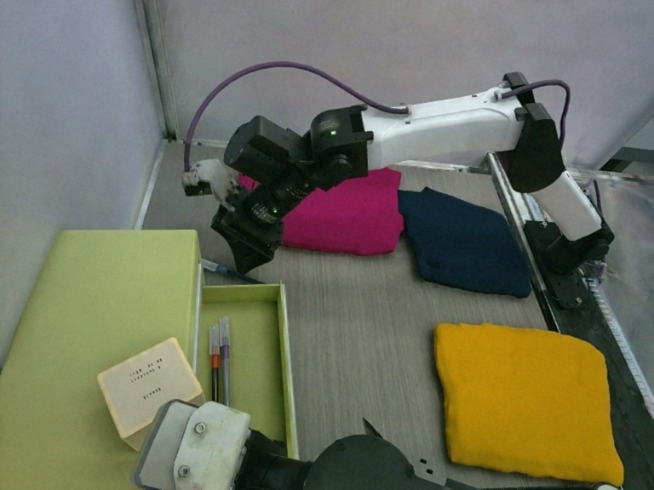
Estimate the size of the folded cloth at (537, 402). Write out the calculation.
Actual size ≈ 25.9 cm
Opposite edges: (443, 392), (609, 411)
Apparent size = √((609 - 443)² + (411 - 392)²) = 167 px
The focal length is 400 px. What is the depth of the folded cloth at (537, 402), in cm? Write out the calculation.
Depth = focal length · actual size / apparent size = 400 · 25.9 / 167 = 62.0 cm
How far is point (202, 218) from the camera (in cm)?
72.2
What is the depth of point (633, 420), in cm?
63.0
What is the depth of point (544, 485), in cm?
55.7
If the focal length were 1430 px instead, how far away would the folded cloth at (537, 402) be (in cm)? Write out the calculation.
Depth = focal length · actual size / apparent size = 1430 · 25.9 / 167 = 221.8 cm
